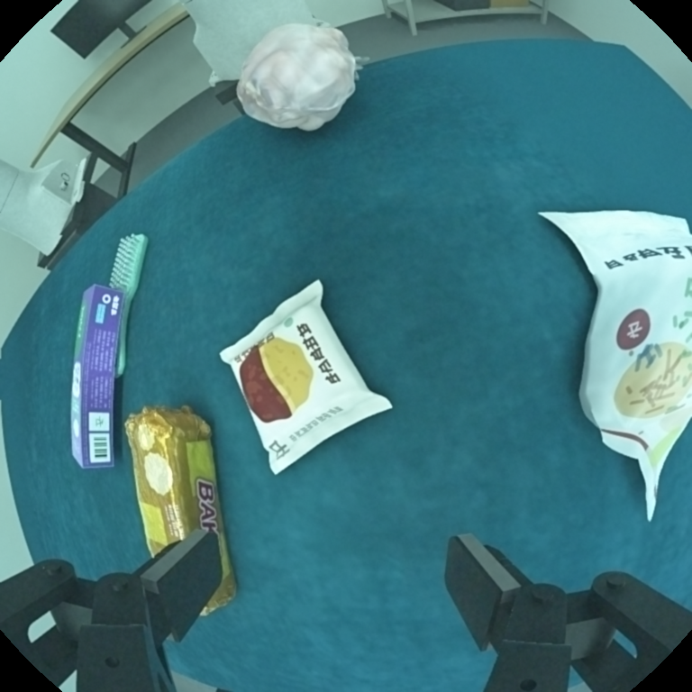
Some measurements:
Straight-line distance, gripper fingertips to the spot at pixel (350, 312)?
154 millimetres
Robot, how far forward along the approach axis is the small white snack packet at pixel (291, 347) from your fingertips?
91 millimetres
how much the gripper must go left-right, up-down and front-back for touching the white snack bag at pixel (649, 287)?
right: 183 millimetres / up: 110 millimetres / forward: 15 millimetres
On which side, left or right, of the fingers is the pinkish-white lumpy ball?
left
how far to strafe and how far to raise or lower to aim at the small white snack packet
left: 29 millimetres / up: 85 millimetres
Could you tell me the side and height adjustment to line the gripper up with the spot at pixel (103, 414)?
left: 238 millimetres / up: 26 millimetres
How much do I need to move up or down, in my own frame, to center the gripper on the pinkish-white lumpy ball?
up: 285 millimetres
wrist view, fingers at the spot at pixel (551, 203), up or down?
up
